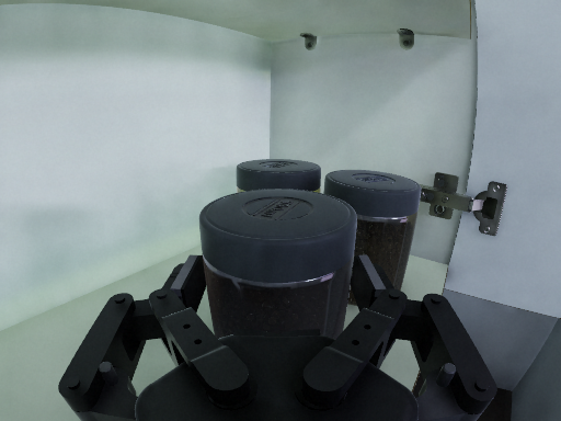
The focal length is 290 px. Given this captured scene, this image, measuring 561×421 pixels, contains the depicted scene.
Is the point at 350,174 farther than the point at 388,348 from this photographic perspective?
Yes

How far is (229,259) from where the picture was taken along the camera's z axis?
128 mm

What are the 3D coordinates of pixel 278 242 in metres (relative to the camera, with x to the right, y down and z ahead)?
(-0.001, 0.014, 0.120)

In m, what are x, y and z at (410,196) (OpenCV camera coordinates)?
(0.103, -0.011, 0.211)

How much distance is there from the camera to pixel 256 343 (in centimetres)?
8.9

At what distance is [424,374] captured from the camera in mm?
92

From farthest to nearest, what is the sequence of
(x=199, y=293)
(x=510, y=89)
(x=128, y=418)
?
1. (x=510, y=89)
2. (x=199, y=293)
3. (x=128, y=418)

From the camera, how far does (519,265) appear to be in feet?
0.815

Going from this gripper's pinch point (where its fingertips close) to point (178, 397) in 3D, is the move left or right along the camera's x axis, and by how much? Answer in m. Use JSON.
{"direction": "left", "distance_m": 0.028}

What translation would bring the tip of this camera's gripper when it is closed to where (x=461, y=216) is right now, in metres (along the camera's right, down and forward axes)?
(0.209, -0.025, 0.121)

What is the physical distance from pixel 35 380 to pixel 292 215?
0.219m

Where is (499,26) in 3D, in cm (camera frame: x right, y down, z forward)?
(23.4, -19.6, 19.7)

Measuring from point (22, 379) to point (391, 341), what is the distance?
9.71 inches

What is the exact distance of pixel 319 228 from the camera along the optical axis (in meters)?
0.131

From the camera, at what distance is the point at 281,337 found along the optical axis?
0.093 meters

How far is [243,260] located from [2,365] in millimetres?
226

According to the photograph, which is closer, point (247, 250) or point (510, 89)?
point (247, 250)

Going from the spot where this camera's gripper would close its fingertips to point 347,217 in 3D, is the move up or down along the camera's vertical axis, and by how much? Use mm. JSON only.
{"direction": "up", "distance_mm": 28}

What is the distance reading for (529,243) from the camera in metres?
0.237

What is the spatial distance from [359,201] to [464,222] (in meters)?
0.166

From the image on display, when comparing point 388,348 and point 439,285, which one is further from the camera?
point 439,285

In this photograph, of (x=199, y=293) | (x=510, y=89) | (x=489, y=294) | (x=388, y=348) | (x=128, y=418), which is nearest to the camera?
(x=128, y=418)

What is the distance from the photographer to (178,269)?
0.143 m

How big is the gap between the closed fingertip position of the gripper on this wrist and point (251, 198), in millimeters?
44

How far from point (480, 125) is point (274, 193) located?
24.0cm

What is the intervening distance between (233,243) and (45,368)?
0.612 feet

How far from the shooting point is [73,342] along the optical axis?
0.172m
